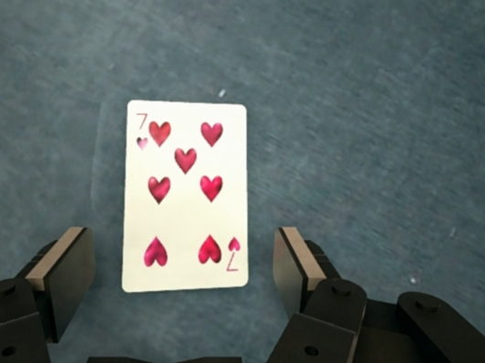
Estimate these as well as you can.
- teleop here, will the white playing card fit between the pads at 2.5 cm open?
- No
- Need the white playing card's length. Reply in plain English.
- Somewhere around 8.7 cm.
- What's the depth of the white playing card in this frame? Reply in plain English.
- Roughly 16.3 cm from the viewpoint.
